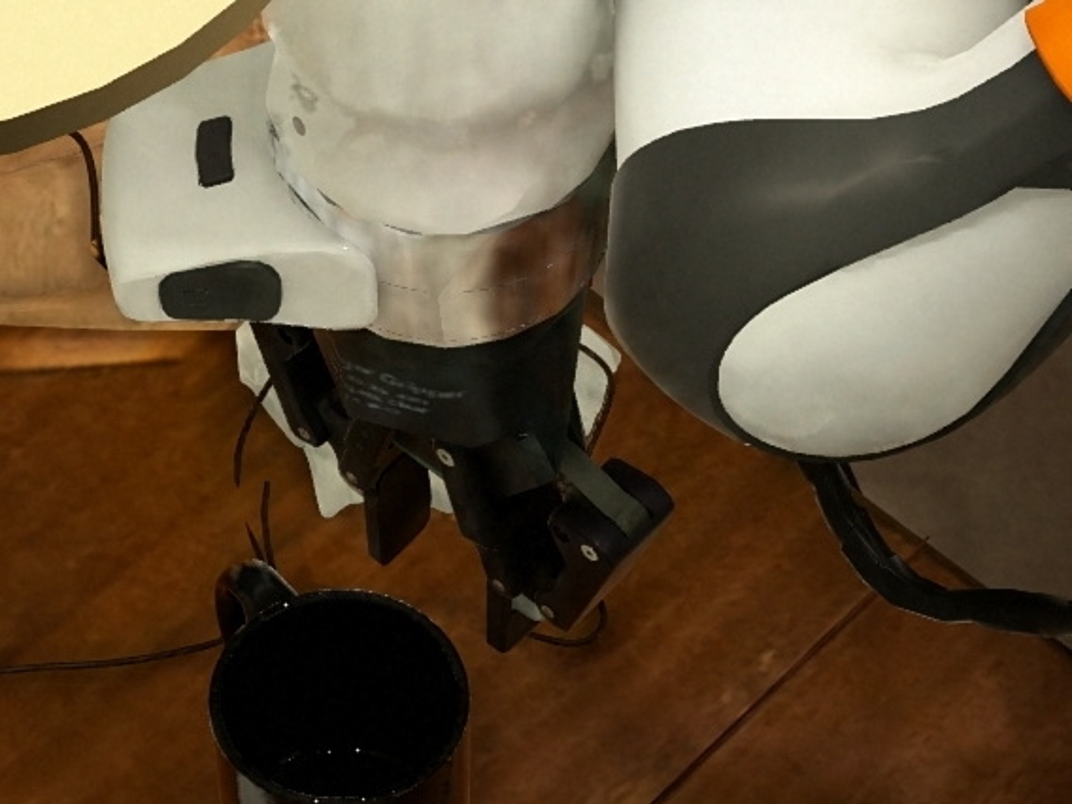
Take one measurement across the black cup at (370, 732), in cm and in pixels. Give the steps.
Actual size ≈ 8.1 cm
Edge pixels: (211, 732), (469, 732)
Size in pixels = 469 - 211 = 258 px
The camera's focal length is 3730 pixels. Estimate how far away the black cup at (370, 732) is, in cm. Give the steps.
Depth = focal length · actual size / size in pixels = 3730 · 8.1 / 258 = 117.1 cm
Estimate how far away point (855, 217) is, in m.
0.775
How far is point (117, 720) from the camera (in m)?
1.293
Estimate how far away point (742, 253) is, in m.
0.784
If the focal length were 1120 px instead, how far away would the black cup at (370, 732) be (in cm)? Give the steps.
Depth = focal length · actual size / size in pixels = 1120 · 8.1 / 258 = 35.2 cm
